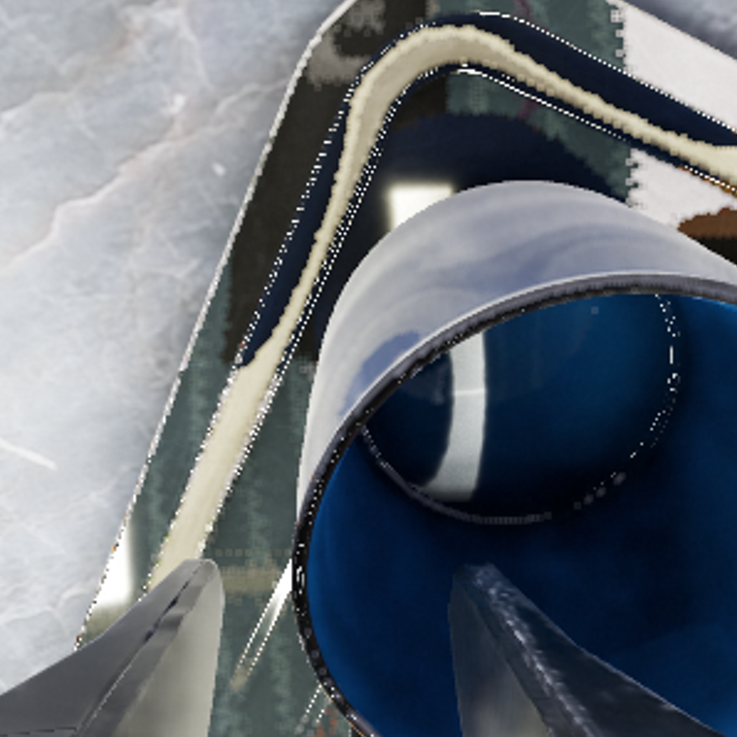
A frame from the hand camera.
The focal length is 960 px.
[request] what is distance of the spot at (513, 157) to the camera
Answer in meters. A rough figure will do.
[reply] Its depth is about 0.20m.
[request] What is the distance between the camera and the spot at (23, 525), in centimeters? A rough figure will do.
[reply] Maybe 23cm.
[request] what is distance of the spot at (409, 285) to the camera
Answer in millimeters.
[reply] Around 146mm.
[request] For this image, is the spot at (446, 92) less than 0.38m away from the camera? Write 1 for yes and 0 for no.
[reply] 1
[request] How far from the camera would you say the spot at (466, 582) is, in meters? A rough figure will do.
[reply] The camera is 0.13m from the spot at (466, 582).
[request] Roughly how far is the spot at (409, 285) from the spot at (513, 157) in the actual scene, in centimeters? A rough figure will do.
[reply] About 6cm apart.
